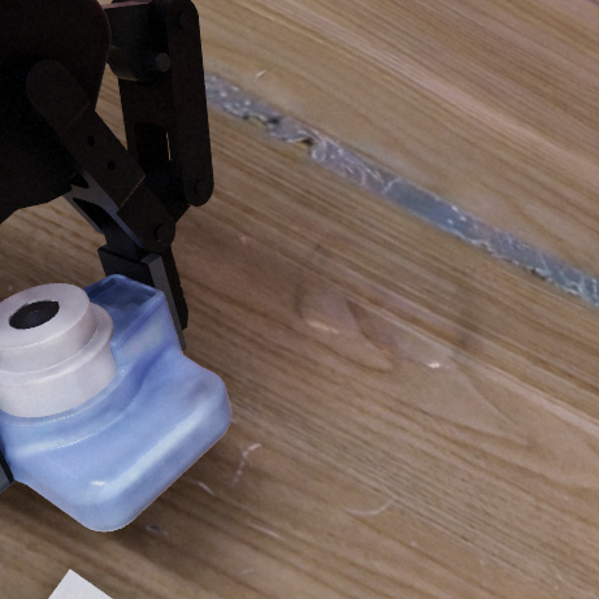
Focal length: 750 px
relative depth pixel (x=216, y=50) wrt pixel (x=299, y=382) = 4 inches
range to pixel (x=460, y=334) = 14 inches
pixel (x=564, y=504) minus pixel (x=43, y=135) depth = 6 inches
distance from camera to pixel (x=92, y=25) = 7 inches
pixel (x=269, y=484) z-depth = 12 inches
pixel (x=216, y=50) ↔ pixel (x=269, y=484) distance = 10 inches
